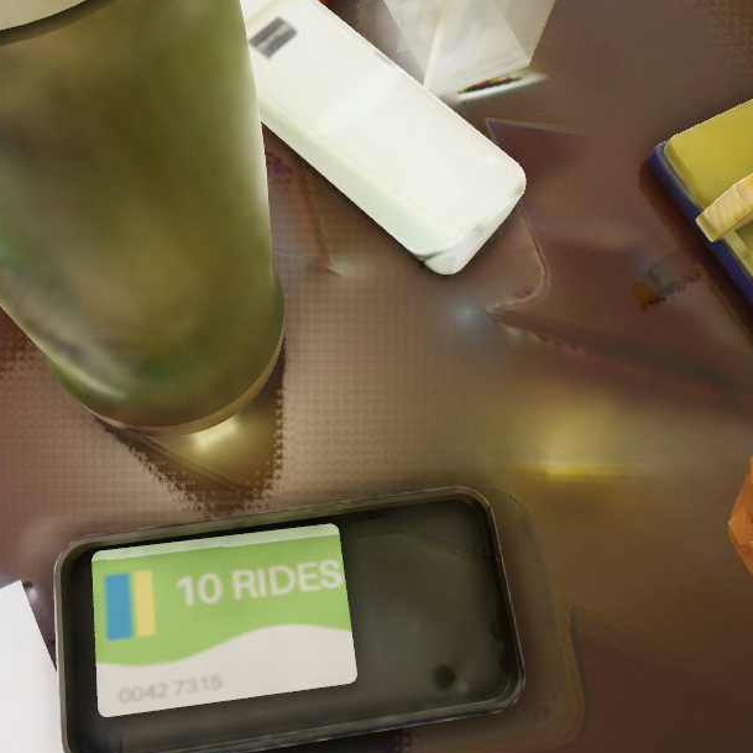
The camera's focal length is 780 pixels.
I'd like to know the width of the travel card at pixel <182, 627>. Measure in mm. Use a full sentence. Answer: The physical width of the travel card at pixel <182, 627> comes out to 52 millimeters.
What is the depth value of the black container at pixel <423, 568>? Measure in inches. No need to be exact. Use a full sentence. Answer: The z-distance from the camera to the black container at pixel <423, 568> is 11 inches.
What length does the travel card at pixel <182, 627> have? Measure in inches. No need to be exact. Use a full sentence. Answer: The longest visible dimension of the travel card at pixel <182, 627> is 3 inches.
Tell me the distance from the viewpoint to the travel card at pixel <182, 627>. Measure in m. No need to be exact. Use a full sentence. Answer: The camera sees the travel card at pixel <182, 627> at a depth of 0.26 meters.
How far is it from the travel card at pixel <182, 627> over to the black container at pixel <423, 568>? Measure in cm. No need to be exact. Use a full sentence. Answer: Taking depth into account, the travel card at pixel <182, 627> and the black container at pixel <423, 568> are 8 centimeters apart.
